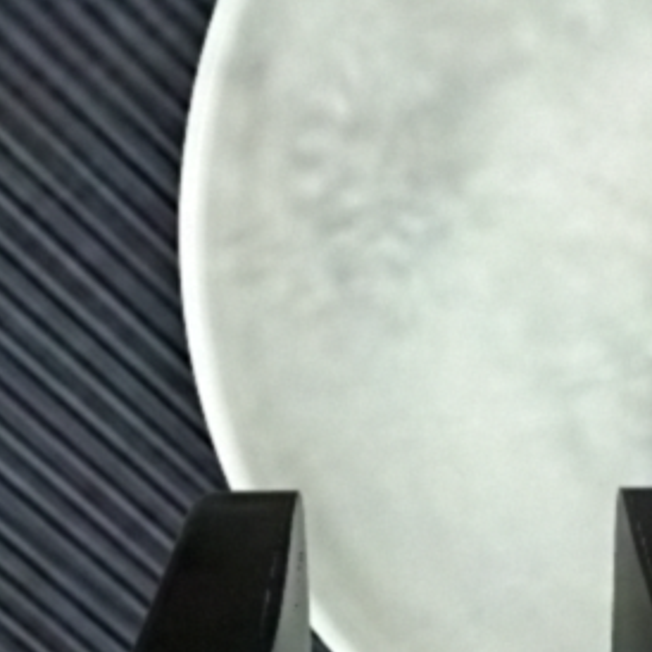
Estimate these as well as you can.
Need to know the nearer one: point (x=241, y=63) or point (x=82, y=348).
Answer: Point (x=241, y=63).
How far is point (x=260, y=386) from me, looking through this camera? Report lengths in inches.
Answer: 6.1 inches.
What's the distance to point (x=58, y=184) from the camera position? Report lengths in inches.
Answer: 6.4 inches.
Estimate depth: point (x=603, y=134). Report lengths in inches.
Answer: 6.0 inches.
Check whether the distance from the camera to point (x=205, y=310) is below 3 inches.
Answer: No.
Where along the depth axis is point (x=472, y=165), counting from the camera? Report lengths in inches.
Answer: 6.0 inches.
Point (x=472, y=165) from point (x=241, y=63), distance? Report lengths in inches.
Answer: 1.0 inches.
